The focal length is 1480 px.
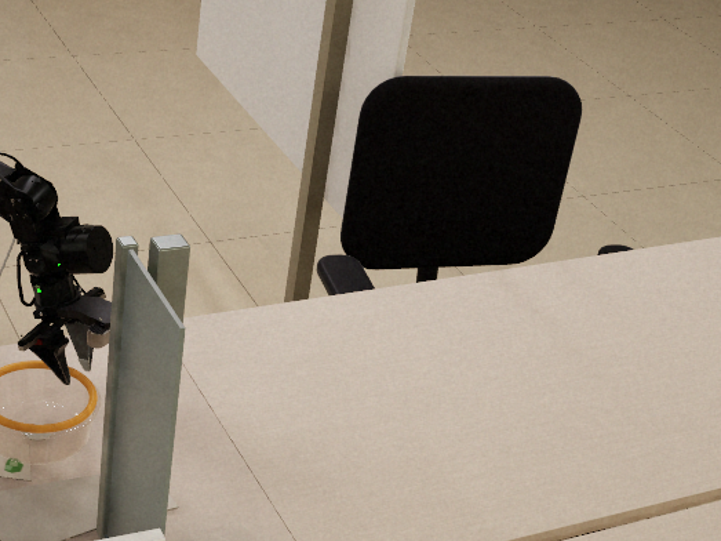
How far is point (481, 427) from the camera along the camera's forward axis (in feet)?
6.982

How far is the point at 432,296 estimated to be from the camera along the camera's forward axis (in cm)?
241.7

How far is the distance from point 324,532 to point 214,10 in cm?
185.9

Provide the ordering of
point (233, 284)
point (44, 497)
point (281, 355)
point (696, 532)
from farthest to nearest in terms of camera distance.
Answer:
point (233, 284) → point (281, 355) → point (696, 532) → point (44, 497)

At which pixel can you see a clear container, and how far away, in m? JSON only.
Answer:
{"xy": [43, 400], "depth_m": 2.021}

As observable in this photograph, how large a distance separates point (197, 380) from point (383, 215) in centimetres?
82.5

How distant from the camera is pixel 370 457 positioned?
2.030 meters

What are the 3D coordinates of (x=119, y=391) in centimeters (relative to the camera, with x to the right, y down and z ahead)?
(-27.6, 13.8, 168.4)

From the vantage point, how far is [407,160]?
280.3 centimetres

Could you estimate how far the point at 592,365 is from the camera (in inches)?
90.97

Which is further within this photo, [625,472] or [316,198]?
[316,198]

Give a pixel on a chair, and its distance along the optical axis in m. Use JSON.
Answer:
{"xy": [423, 180], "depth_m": 2.838}

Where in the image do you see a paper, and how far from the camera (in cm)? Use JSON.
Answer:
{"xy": [57, 514], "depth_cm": 183.3}

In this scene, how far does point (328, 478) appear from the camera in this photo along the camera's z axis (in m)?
1.978

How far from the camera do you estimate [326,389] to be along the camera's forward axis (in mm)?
2150

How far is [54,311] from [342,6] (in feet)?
3.712

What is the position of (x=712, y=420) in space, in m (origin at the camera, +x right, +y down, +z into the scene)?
(0.526, 0.224, 2.229)

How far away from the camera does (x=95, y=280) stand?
12.102ft

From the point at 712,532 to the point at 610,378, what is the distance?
35.0cm
